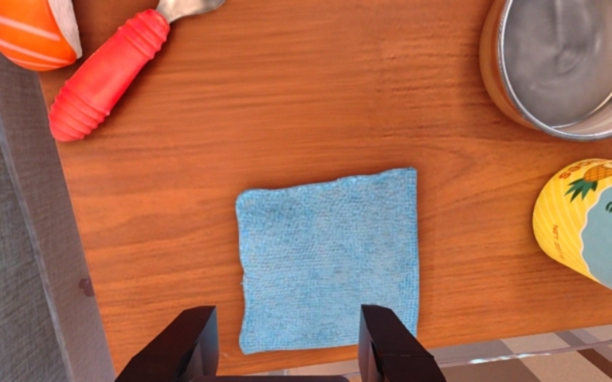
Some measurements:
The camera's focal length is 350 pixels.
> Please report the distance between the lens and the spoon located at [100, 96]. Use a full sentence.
From the lens, the spoon located at [100, 96] is about 6.5 in away.
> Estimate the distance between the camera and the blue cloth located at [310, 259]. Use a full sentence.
The blue cloth located at [310, 259] sits 7.7 in from the camera.
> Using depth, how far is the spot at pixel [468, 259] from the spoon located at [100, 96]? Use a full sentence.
A straight line from the spot at pixel [468, 259] to the spoon located at [100, 96] would be 8.6 in long.
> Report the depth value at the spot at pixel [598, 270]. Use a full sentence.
The distance between the camera and the spot at pixel [598, 270] comes out to 6.5 in.
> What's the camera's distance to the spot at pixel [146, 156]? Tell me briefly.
The depth of the spot at pixel [146, 156] is 7.4 in.
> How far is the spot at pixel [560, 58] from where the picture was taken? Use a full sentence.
The spot at pixel [560, 58] is at a depth of 7.3 in.
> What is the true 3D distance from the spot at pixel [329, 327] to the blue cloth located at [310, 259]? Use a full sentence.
Measured point to point, the spot at pixel [329, 327] and the blue cloth located at [310, 259] are 1.8 in apart.
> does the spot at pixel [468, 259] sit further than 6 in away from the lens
Yes.
